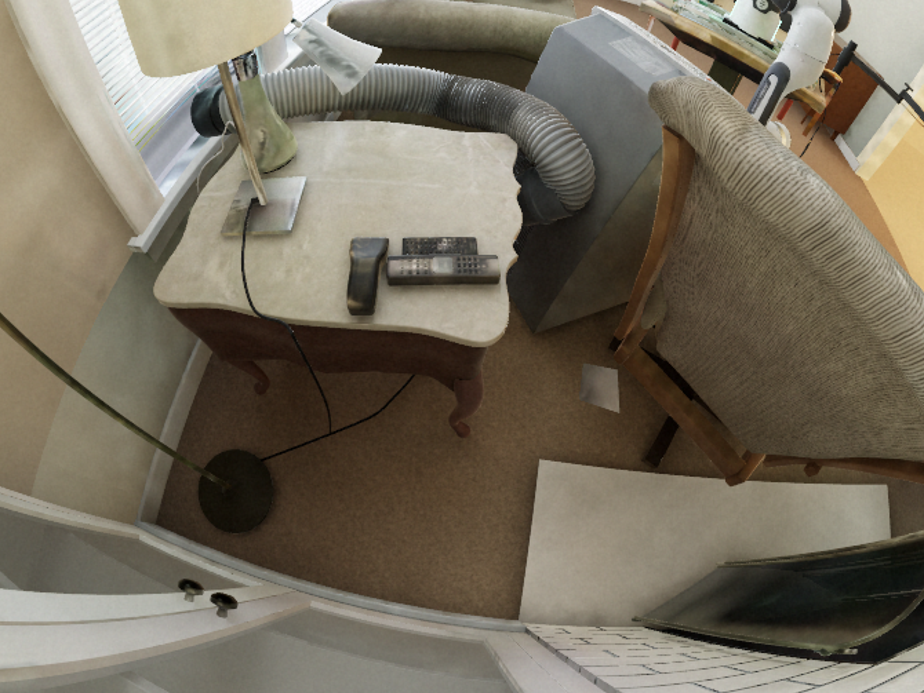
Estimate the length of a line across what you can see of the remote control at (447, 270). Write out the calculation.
Physical size: about 18.7 cm
Edge pixels: (386, 270), (500, 270)
Size in the image = 500 - 386 = 114 px
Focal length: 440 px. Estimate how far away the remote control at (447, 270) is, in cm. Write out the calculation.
Depth = focal length * physical size / size in the image = 440 * 18.7 / 114 = 72.2 cm
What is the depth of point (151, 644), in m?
0.245
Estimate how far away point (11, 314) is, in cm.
46.0
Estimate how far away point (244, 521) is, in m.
0.987
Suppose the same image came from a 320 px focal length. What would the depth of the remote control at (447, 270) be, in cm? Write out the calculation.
Depth = focal length * physical size / size in the image = 320 * 18.7 / 114 = 52.5 cm
